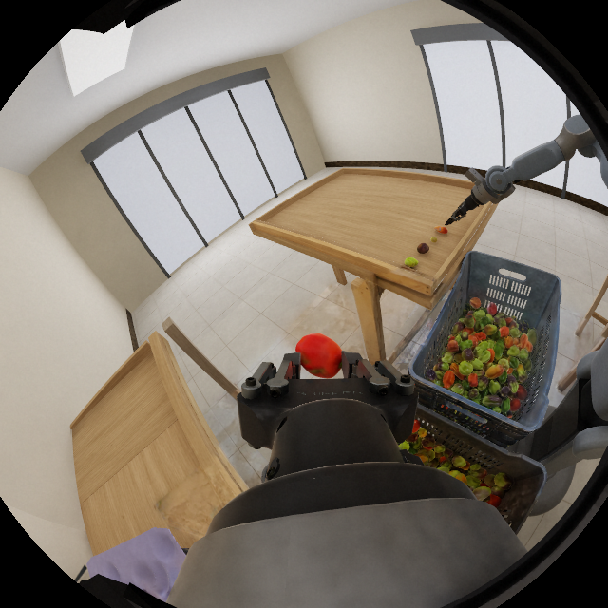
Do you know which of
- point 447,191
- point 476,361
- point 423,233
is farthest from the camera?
point 447,191

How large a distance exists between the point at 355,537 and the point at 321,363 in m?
0.186

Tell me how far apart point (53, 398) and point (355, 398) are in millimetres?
1494

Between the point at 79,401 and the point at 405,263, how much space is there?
1795mm

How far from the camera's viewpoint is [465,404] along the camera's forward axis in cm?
46.8

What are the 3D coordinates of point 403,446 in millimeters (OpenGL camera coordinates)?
(269, -384, -558)

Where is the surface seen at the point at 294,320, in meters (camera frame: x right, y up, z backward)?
(-0.084, -0.140, -2.078)

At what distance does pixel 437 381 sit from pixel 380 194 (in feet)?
3.544

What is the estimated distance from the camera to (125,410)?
734mm

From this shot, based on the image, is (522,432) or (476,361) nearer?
(522,432)

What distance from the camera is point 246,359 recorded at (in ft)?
6.400

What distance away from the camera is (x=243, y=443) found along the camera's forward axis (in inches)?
56.64

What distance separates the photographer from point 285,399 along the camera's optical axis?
0.113 meters

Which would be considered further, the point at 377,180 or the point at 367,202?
the point at 377,180

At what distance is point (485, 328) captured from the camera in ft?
2.385

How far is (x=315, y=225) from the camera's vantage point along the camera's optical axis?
4.174 feet

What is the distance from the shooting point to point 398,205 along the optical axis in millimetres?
1156
